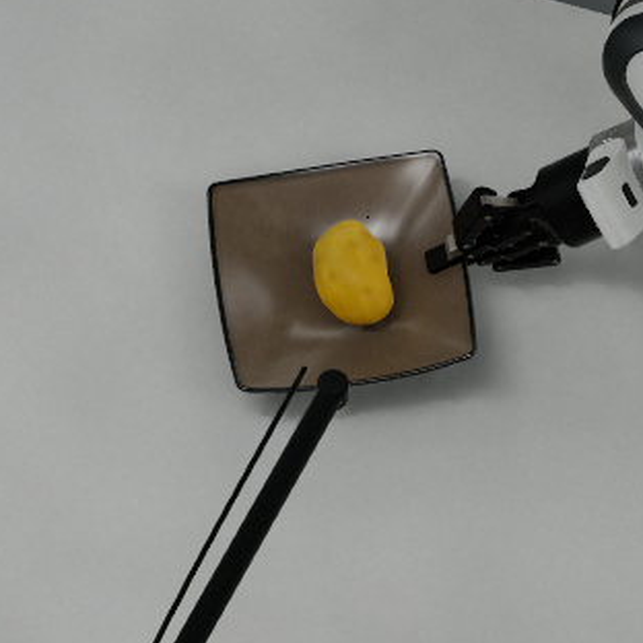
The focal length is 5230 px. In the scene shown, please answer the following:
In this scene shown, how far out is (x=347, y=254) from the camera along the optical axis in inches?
175.24

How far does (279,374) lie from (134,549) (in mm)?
192

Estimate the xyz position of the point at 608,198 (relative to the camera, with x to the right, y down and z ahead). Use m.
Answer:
(0.238, -0.101, 4.326)

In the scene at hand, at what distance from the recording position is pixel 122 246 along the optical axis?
4548mm

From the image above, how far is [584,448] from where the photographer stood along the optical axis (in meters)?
4.459

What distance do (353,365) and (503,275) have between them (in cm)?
18.1

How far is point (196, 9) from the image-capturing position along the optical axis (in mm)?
4661

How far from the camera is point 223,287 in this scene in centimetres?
447.2

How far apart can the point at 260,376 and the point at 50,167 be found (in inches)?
11.94

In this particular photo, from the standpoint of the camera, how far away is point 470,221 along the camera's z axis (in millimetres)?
4410

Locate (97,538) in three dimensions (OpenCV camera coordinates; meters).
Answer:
(-0.189, 0.184, 4.416)

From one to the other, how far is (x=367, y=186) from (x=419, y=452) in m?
0.240

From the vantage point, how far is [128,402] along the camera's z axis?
4477 mm

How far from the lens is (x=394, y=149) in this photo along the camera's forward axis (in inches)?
180.90

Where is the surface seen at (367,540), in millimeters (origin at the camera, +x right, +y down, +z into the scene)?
(39, 185, 4417)

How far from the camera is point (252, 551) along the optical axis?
337.7cm
